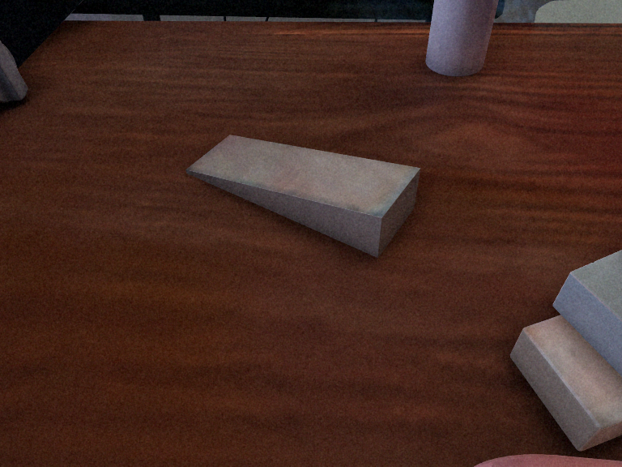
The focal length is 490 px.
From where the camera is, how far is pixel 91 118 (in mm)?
239

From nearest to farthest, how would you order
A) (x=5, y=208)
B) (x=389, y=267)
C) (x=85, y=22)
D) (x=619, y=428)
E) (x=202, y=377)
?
(x=619, y=428), (x=202, y=377), (x=389, y=267), (x=5, y=208), (x=85, y=22)

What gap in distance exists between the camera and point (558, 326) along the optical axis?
13.3 centimetres

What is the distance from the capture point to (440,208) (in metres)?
0.187

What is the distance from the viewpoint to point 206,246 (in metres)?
0.177

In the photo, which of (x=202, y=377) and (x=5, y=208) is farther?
(x=5, y=208)

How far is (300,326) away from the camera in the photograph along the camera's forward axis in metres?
0.152

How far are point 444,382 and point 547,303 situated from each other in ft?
0.148

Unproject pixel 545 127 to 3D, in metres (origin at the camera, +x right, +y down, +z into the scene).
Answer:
(0.104, -0.047, 0.220)

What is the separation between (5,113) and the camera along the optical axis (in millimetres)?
245

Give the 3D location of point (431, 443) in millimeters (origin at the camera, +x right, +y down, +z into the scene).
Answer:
(31, 54, 127)

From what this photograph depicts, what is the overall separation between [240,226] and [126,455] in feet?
0.281

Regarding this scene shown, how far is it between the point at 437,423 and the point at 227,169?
0.122m

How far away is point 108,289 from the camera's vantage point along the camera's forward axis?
165 millimetres

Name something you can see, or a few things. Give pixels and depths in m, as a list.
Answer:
- white rectangular block [605,289]: 0.123 m
- tall cylinder [468,30]: 0.236 m
- stove knob [6,80]: 0.238 m
- long wooden wedge block [331,207]: 0.167 m

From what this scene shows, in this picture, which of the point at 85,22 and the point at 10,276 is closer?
the point at 10,276

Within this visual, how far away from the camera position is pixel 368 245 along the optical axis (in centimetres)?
16.9
